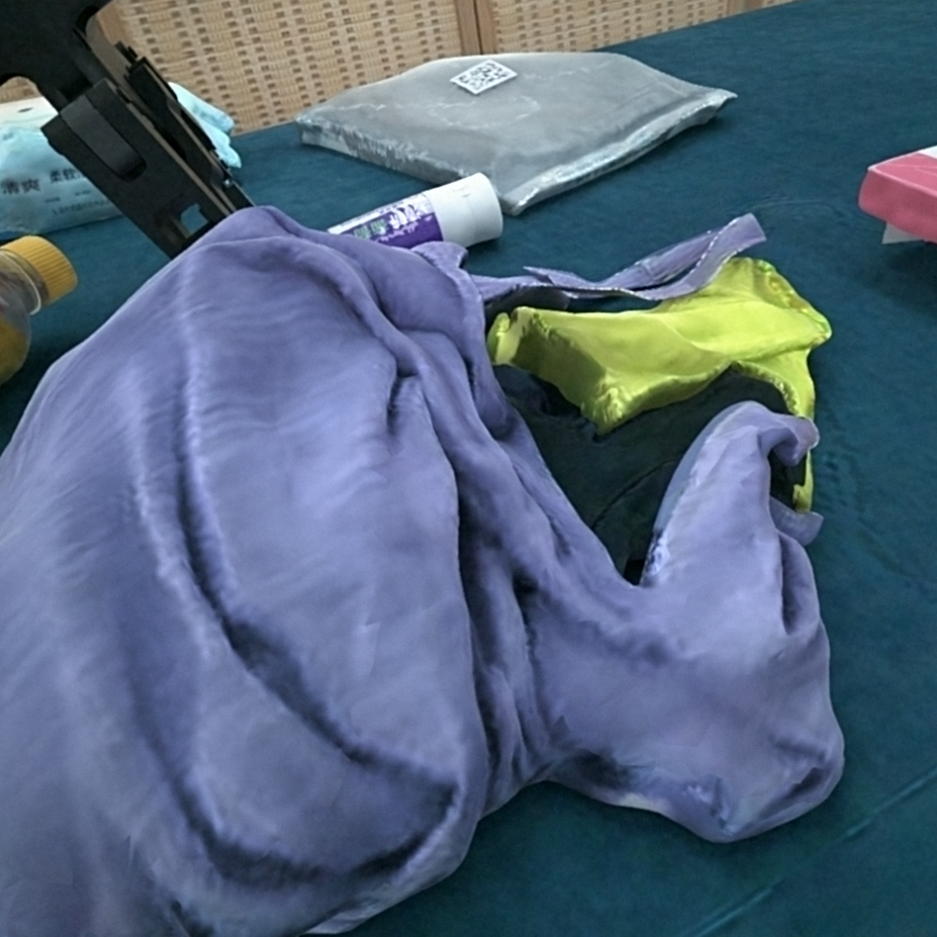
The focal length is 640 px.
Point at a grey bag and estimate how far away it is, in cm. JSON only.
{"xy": [525, 144], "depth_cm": 37.3}
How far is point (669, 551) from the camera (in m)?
0.111
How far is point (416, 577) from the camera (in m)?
0.093
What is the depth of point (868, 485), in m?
0.172
